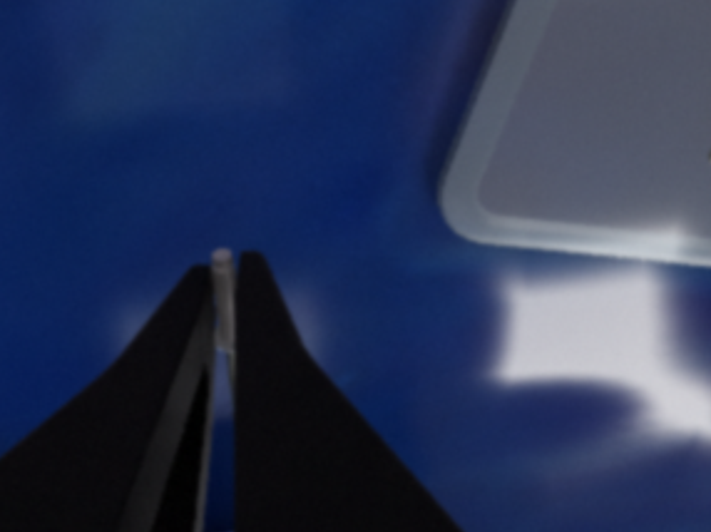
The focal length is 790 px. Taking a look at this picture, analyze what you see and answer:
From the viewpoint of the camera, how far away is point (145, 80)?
14.2 cm

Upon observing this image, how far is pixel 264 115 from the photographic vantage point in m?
0.151

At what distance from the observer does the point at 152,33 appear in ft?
0.449

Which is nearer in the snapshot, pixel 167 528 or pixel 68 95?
pixel 167 528

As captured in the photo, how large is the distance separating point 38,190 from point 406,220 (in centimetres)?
7.7

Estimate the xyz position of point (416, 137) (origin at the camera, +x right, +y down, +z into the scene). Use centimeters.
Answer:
(1.2, -2.6, 16.1)

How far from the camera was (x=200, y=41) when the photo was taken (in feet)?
0.458

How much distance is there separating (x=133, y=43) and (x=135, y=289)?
0.056m

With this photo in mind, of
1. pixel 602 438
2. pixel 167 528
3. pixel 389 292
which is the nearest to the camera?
pixel 167 528

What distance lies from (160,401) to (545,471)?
18.3cm

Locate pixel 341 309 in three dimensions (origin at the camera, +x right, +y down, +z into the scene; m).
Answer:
(-0.003, 0.010, 0.185)

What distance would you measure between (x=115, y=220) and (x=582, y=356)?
0.124m

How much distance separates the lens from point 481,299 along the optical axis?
0.631 ft

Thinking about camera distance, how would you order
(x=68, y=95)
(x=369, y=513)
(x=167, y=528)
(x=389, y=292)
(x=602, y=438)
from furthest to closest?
(x=602, y=438)
(x=389, y=292)
(x=68, y=95)
(x=167, y=528)
(x=369, y=513)

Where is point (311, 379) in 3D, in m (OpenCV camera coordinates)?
(-0.004, 0.011, 0.078)

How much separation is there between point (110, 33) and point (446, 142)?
2.74 inches

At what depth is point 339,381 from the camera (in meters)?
0.199

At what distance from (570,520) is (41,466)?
220mm

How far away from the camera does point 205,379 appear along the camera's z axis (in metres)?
0.111

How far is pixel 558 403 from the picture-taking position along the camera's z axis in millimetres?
221

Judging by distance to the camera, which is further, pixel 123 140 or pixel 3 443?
pixel 3 443

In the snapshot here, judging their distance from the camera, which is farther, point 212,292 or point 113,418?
point 212,292

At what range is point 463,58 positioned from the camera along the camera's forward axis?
153 mm
